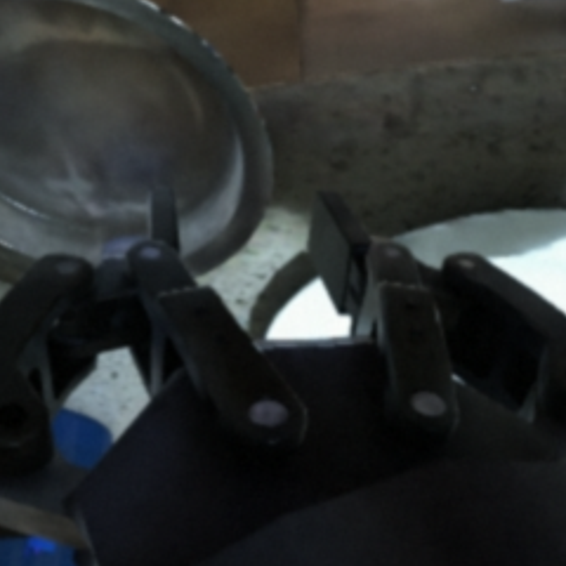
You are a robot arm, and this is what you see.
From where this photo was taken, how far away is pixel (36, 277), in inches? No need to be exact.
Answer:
4 in or so.
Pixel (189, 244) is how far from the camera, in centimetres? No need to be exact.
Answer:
Depth: 22 cm.
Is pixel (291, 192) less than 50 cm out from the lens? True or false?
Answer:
True
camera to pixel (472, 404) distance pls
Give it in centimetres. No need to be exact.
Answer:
Approximately 10 cm.
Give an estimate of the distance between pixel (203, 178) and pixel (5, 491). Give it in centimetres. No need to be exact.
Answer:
Roughly 15 cm in a straight line.
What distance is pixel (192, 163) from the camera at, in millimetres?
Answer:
203 mm.
